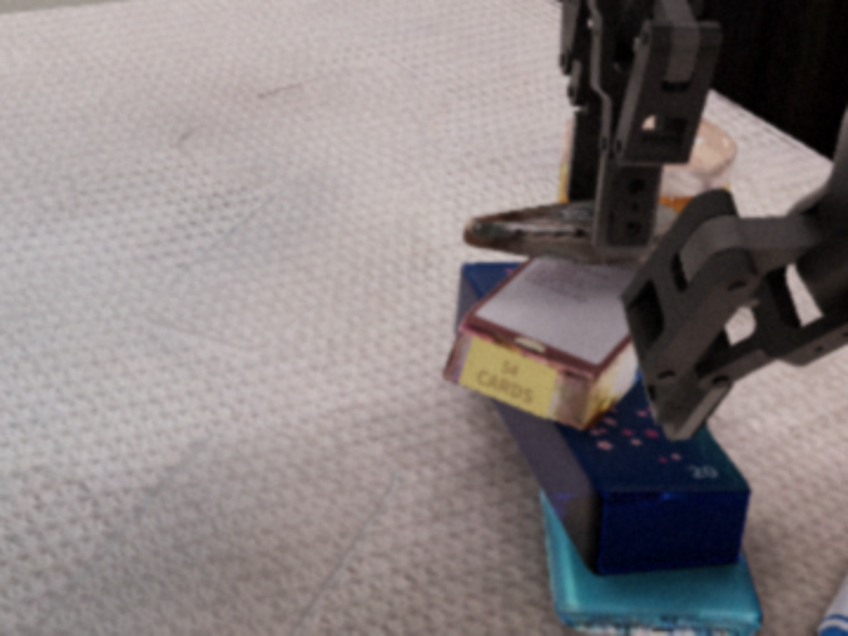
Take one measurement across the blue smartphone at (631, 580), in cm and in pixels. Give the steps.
Physical size ≈ 7.5 cm
Opposite edges: (548, 557), (762, 617)
Apparent size = √((762 - 548)² + (617 - 557)²) = 222 px
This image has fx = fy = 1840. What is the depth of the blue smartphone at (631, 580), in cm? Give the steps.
Depth = focal length · physical size / apparent size = 1840 · 7.5 / 222 = 62.2 cm
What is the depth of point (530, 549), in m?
0.64
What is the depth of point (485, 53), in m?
1.11
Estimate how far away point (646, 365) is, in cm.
47.7
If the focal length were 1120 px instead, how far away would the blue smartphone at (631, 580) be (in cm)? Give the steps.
Depth = focal length · physical size / apparent size = 1120 · 7.5 / 222 = 37.8 cm
